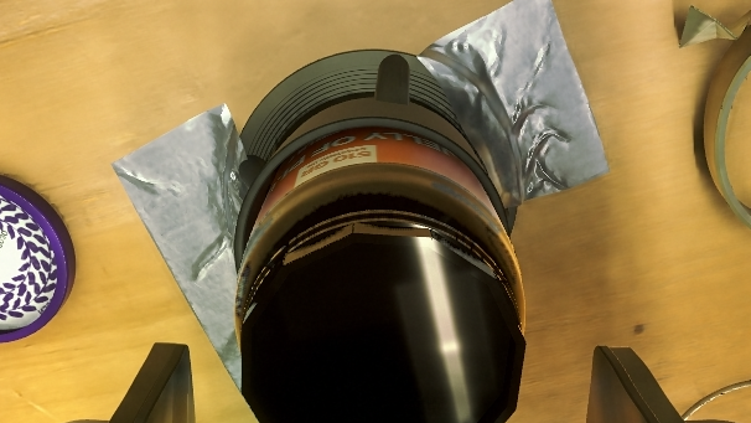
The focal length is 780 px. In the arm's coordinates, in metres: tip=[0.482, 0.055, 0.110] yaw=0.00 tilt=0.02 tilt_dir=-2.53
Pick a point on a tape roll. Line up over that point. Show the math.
Tape roll: at (714, 150)
Going straight down, the gripper lands at: (380, 215)
Offset right in the picture: about 0.110 m
Offset up in the picture: about 0.028 m
Picture right, in the arm's axes = (cos(yaw), sin(yaw)) = (cos(0.00), sin(0.00)) = (1.000, 0.000)
Picture up, in the arm's axes = (-sin(yaw), cos(yaw)) = (0.000, 1.000)
Move = offset right * picture right + offset up * picture up = 0.110 * (1.000, 0.000) + 0.028 * (0.000, 1.000) = (0.110, 0.028) m
New position = tip + move = (0.482, 0.055) + (0.110, 0.028) = (0.592, 0.083) m
Distance to move = sqrt(0.110^2 + 0.028^2) = 0.114 m
Lined up before the move (within 0.02 m)? 0.114 >= 0.02, so no
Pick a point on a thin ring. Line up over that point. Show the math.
Thin ring: at (714, 396)
Going straight down, the gripper lands at: (380, 215)
Offset right in the picture: about 0.133 m
Offset up in the picture: about -0.075 m
Picture right, in the arm's axes = (cos(yaw), sin(yaw)) = (cos(0.00), sin(0.00)) = (1.000, 0.000)
Picture up, in the arm's axes = (-sin(yaw), cos(yaw)) = (0.000, 1.000)
Move = offset right * picture right + offset up * picture up = 0.133 * (1.000, 0.000) + (-0.075) * (0.000, 1.000) = (0.133, -0.075) m
New position = tip + move = (0.482, 0.055) + (0.133, -0.075) = (0.615, -0.020) m
Distance to move = sqrt(0.133^2 + (-0.075)^2) = 0.153 m
Lined up before the move (within 0.02 m)? 0.153 >= 0.02, so no
